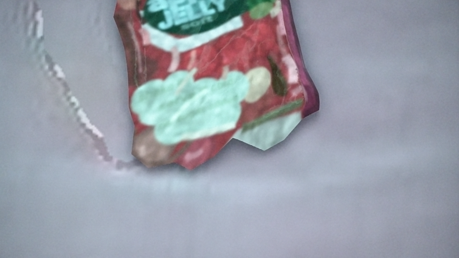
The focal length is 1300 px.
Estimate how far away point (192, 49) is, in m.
0.666
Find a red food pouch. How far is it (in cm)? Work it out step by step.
Position in the image: (226, 87)
Endpoints: (128, 88), (304, 65)
Size in pixels = √((304 - 128)² + (88 - 65)²) = 177 px
Real size ≈ 9.2 cm
Distance from the camera = focal length · real size / size in pixels = 1300 · 9.2 / 177 = 67.6 cm
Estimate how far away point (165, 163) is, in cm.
67.5
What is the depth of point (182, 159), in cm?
67.4
